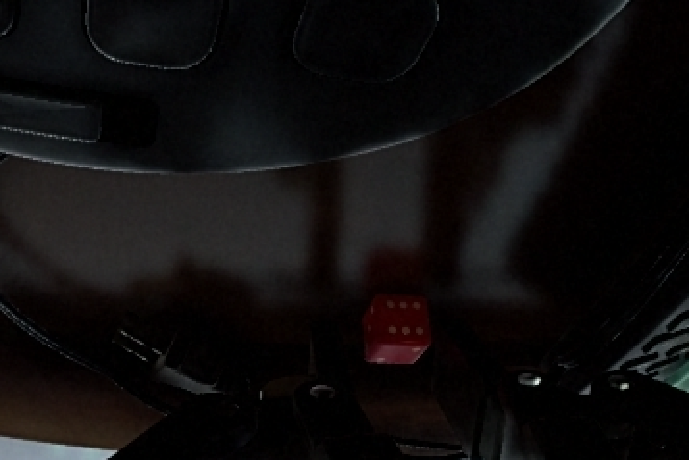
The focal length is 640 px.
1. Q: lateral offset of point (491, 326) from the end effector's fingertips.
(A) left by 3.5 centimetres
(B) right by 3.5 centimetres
(B) right by 3.5 centimetres
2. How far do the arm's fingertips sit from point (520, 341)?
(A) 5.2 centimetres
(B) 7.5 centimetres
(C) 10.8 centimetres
(A) 5.2 centimetres
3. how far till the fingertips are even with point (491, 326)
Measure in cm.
1.4 centimetres
